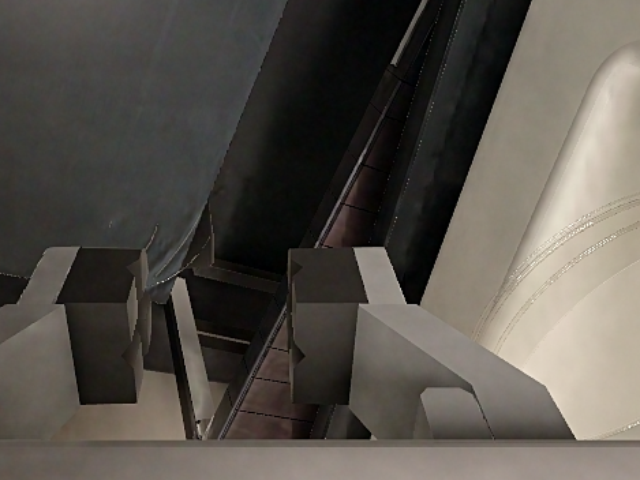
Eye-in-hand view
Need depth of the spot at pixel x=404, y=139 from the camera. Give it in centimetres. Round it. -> About 20 centimetres.
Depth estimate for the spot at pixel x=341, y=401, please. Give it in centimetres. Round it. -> 9 centimetres from the camera.
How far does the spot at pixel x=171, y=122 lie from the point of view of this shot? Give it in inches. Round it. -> Roughly 8 inches.
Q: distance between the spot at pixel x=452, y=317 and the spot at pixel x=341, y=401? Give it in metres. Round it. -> roughly 0.10 metres
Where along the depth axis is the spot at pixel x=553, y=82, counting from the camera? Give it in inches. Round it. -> 6 inches.
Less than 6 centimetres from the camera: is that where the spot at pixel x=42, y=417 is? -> No
